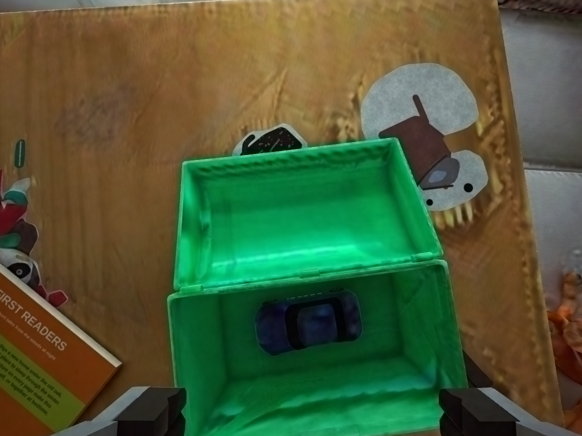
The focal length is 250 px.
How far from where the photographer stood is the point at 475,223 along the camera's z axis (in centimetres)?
18.1

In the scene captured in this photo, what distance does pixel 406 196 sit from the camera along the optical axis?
0.15 meters

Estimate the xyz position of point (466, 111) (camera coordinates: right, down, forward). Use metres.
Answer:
(0.135, -0.082, 0.190)

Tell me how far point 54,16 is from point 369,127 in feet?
0.82

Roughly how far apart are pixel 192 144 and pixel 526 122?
97.9cm

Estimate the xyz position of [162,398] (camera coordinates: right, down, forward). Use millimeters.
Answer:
(-34, 48, 66)

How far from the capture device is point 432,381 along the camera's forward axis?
0.14m

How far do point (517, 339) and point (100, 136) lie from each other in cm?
33.6

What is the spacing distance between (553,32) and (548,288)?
0.78 metres

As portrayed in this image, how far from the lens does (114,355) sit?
173 millimetres

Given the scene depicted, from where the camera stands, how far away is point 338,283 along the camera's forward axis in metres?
0.17

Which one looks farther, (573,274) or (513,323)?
(573,274)

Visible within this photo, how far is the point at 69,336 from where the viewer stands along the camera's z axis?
168 millimetres

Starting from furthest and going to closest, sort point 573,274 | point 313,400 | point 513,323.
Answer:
point 573,274 > point 513,323 > point 313,400

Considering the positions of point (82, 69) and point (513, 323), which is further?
point (82, 69)

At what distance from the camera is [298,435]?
0.12 meters

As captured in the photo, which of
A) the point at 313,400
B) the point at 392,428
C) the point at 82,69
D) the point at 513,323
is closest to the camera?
the point at 392,428

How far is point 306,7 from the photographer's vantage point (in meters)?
0.20

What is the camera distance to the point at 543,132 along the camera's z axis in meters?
0.73

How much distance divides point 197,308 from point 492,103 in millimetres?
255

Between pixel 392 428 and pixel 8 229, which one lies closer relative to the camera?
pixel 392 428

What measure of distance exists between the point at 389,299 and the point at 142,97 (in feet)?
0.76

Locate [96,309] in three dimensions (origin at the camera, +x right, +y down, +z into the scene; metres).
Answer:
(-0.134, 0.064, 0.177)
